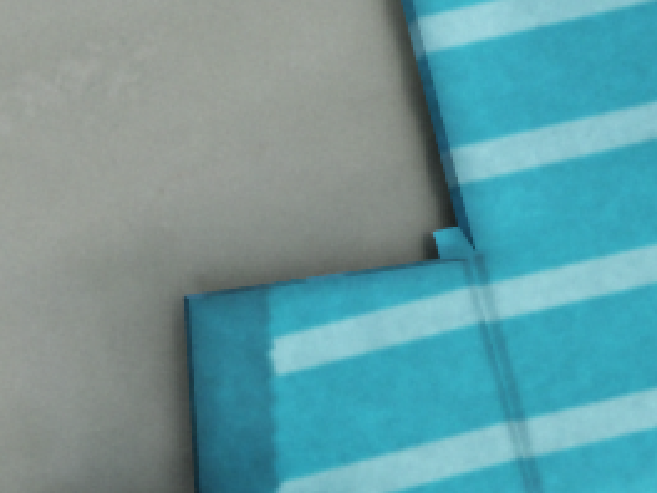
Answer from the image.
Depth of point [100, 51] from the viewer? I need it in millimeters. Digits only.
110

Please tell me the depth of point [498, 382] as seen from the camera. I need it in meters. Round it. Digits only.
0.11

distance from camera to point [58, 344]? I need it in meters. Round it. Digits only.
0.10

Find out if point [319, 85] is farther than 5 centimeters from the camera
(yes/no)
Yes.

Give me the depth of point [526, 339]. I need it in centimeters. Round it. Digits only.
11

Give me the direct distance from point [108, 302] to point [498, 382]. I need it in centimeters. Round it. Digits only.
8

